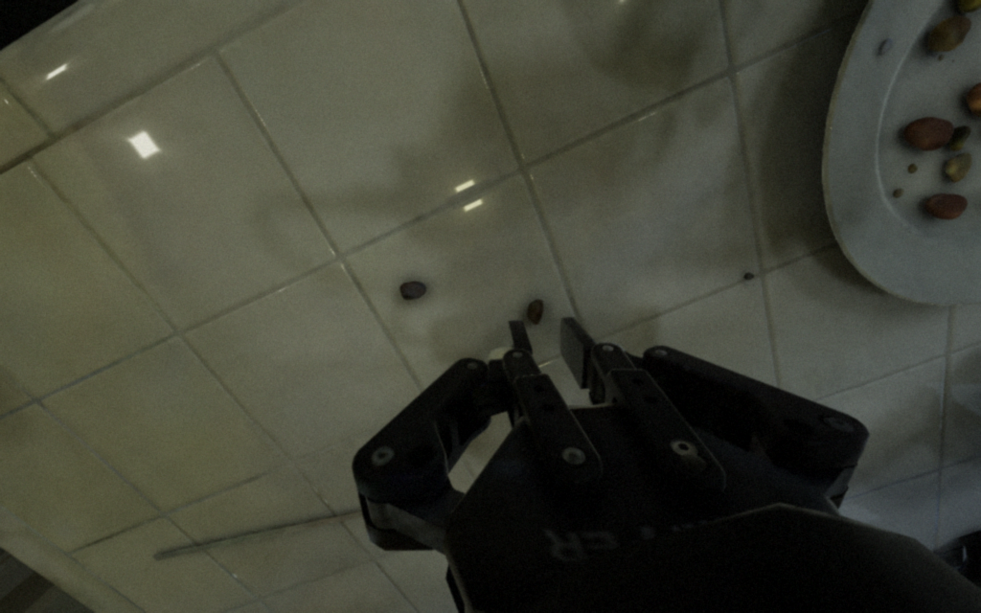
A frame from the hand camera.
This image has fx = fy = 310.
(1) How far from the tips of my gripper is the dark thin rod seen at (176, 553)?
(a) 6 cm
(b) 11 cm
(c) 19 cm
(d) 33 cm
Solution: d
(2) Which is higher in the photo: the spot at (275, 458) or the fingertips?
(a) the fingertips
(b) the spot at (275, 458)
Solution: a
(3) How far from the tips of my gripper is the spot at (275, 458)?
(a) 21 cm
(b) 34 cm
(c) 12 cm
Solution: a
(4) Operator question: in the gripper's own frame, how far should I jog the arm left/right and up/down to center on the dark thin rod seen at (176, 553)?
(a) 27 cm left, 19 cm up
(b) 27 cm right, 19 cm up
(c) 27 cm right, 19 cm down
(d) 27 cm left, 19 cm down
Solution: d
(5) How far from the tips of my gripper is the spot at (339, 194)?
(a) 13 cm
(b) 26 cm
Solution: a
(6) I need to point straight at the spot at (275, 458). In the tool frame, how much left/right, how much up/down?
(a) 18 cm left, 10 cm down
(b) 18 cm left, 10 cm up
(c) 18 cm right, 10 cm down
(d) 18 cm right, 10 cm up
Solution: a
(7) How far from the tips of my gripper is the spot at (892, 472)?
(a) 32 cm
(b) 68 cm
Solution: a
